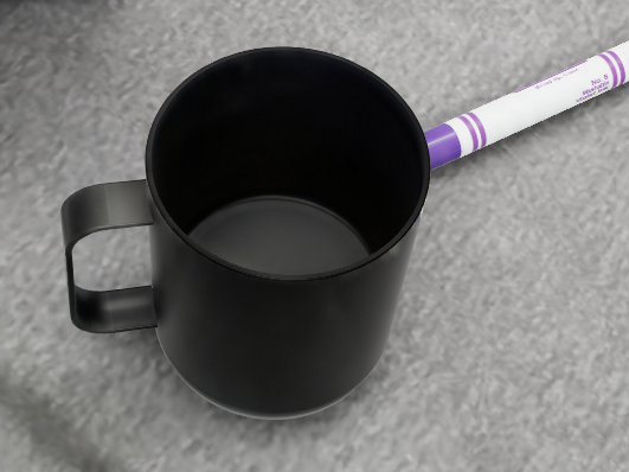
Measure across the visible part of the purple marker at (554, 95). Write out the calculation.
True size ≈ 1.4 cm
Edges: (546, 77), (561, 111)
Size in the image = √((561 − 546)² + (111 − 77)²) = 37 px
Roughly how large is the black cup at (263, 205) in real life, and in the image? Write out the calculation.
True size ≈ 11.4 cm
Edges: (173, 367), (346, 59)
Size in the image = √((346 − 173)² + (367 − 59)²) = 353 px
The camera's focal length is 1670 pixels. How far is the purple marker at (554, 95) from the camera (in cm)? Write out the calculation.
Depth = focal length × true size ÷ size in the image = 1670 × 1.4 ÷ 37 = 63.2 cm
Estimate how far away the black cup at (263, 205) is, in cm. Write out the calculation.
Depth = focal length × true size ÷ size in the image = 1670 × 11.4 ÷ 353 = 53.9 cm
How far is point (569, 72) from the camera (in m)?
0.63
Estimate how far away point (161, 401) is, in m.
0.55
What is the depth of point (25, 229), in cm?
58.4
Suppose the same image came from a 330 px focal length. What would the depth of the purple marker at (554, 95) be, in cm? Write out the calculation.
Depth = focal length × true size ÷ size in the image = 330 × 1.4 ÷ 37 = 12.5 cm
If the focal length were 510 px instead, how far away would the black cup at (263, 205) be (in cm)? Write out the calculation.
Depth = focal length × true size ÷ size in the image = 510 × 11.4 ÷ 353 = 16.5 cm
